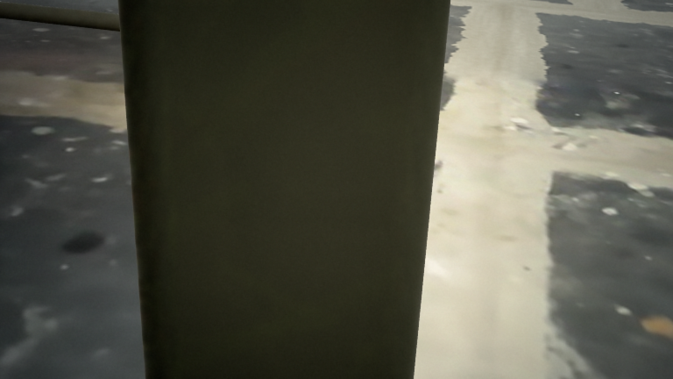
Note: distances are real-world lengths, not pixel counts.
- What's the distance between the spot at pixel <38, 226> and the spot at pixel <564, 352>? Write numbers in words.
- forty-two centimetres
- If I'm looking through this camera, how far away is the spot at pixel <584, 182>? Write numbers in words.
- seventy-nine centimetres
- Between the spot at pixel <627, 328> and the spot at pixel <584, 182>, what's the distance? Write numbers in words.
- twenty-five centimetres
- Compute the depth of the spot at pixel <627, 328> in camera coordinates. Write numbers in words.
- fifty-seven centimetres
